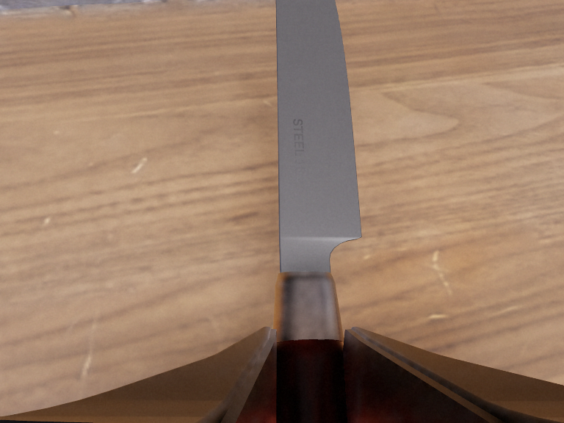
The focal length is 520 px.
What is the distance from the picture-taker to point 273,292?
8.03 inches

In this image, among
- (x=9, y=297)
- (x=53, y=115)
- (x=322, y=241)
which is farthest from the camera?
(x=53, y=115)

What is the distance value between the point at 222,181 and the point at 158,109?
0.047 m

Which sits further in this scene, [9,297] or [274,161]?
[274,161]

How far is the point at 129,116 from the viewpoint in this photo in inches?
9.18

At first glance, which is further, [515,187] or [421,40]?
[421,40]

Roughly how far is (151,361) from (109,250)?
4.7 cm

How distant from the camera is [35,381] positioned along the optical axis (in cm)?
17.9

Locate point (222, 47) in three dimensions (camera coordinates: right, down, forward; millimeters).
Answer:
(-29, -81, 259)

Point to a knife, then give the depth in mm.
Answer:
[322, 134], 126 mm

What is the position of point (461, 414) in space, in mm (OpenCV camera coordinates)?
(14, 15, 40)

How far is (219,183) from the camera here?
223mm

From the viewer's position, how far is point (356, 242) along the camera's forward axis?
21.8 centimetres

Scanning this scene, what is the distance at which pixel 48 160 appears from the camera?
218mm

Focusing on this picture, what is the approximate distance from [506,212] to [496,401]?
215mm

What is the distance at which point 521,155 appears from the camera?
251 millimetres

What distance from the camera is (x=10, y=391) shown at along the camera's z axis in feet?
0.579

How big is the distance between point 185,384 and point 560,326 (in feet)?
0.689
